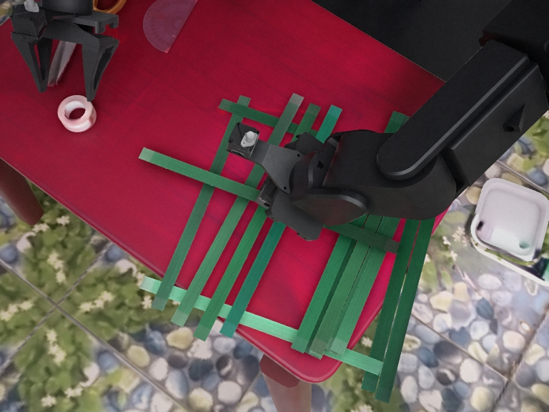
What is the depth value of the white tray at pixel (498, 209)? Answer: 1263 millimeters
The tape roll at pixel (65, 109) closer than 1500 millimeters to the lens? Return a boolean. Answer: true
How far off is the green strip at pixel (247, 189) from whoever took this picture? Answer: 716 millimeters
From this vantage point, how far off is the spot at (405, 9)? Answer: 1145 millimeters
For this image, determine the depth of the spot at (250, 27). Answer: 820 millimeters
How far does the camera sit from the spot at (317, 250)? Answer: 712 millimeters
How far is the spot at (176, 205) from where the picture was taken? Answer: 727 millimeters
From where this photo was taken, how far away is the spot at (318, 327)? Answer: 675 millimeters
